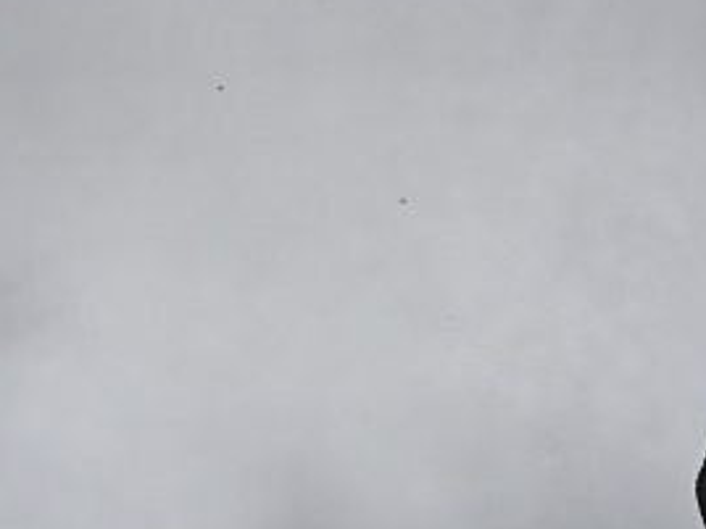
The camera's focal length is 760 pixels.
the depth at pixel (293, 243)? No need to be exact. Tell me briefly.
Pixel (293, 243) appears at a camera distance of 10 inches.
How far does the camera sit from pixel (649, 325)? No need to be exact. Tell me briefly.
The scene depth at pixel (649, 325) is 10 inches.
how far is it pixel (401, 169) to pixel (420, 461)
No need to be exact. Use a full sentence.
A straight line from pixel (401, 169) to pixel (420, 461) would be 4 inches long.
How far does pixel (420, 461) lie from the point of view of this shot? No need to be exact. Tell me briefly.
The distance from the camera to pixel (420, 461) is 10 inches.
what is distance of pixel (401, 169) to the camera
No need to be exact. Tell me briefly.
By my estimate, pixel (401, 169) is 11 inches from the camera.
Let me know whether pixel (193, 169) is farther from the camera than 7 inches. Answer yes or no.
Yes.
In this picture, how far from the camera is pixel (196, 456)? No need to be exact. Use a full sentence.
The distance between the camera and pixel (196, 456) comes out to 9 inches.
